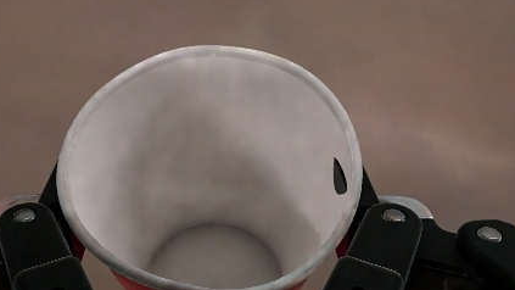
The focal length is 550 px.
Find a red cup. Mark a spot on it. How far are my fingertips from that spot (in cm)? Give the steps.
Where the fingertips would meet: pixel (212, 151), depth ~ 16.9 cm
Red cup: pixel (197, 200), depth ~ 20.4 cm
Forward = object depth - fingertip depth = 20.4 - 16.9 = 3.5 cm
Right of the fingertips ~ -0.6 cm
Down from the fingertips ~ 2.0 cm
Straight-line distance = sqrt(forward**2 + right**2 + down**2) = sqrt(3.5**2 + (-0.6)**2 + 2.0**2) = 4.1 cm
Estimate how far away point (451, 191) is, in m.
0.304
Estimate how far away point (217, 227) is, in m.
0.213
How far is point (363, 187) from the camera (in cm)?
13.1
